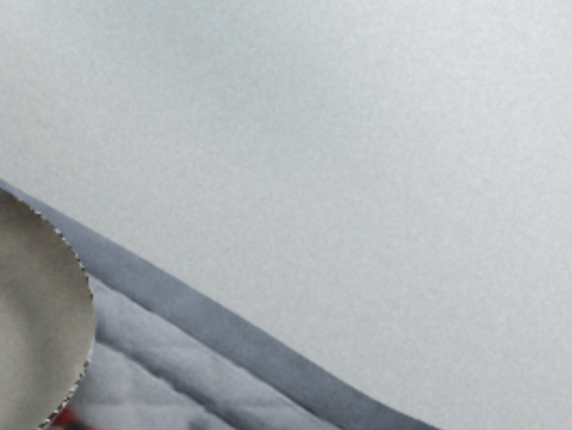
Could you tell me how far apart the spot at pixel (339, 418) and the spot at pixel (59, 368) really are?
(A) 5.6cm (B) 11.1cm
B
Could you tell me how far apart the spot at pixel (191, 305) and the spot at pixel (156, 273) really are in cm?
2.4cm
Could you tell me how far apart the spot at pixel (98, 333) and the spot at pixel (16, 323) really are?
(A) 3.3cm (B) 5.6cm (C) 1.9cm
A
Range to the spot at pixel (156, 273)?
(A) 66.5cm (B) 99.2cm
A
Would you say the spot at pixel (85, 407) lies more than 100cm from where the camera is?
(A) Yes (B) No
B
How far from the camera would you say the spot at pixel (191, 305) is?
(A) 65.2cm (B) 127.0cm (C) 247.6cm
A
